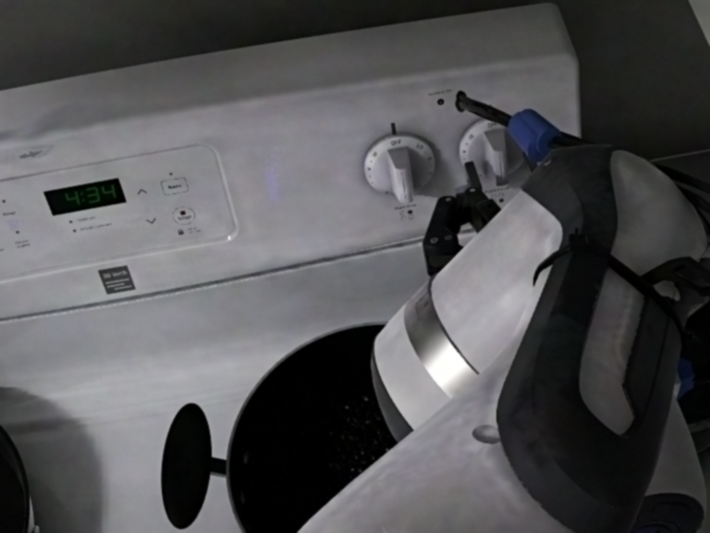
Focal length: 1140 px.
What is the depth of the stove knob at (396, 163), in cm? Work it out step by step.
Actual size ~ 5.3 cm
Opposite edges: (369, 149), (428, 180)
Size in the image = sqrt((428 - 369)**2 + (180 - 149)**2) = 67 px
Depth = focal length * actual size / size in the image = 1140 * 5.3 / 67 = 90.2 cm
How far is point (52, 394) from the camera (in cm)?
101.8
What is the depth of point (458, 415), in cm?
38.2
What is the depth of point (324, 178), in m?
0.86
